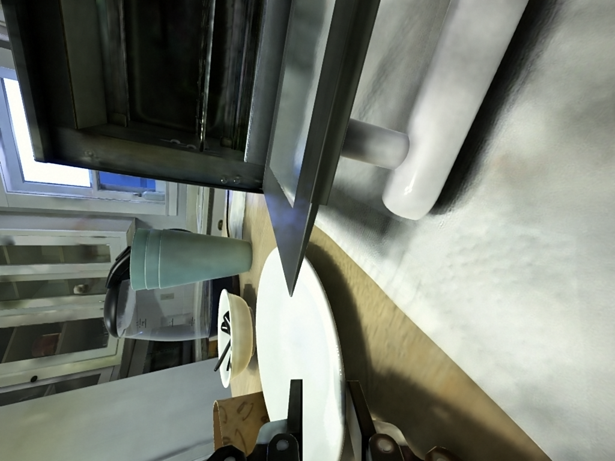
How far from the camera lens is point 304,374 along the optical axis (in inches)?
7.48

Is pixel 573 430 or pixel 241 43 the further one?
pixel 241 43

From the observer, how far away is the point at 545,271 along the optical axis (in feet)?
0.21

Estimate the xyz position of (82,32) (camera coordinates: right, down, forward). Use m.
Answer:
(-0.186, -0.164, 0.188)

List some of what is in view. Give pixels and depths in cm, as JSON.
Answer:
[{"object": "oven rack", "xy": [205, 101], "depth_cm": 20.3}]

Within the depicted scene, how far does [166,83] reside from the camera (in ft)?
1.17

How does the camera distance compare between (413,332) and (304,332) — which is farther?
(304,332)

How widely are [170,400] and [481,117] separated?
1565mm

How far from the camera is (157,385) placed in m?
1.19

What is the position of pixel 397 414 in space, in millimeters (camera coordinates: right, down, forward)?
(45, 93, 114)

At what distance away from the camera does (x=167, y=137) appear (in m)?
0.27

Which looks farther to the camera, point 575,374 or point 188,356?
point 188,356

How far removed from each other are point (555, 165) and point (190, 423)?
148.5 cm

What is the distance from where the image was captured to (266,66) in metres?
0.20

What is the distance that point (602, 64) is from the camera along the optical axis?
5.8cm

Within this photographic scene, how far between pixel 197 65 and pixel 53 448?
1493 millimetres

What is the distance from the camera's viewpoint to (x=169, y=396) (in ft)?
3.77
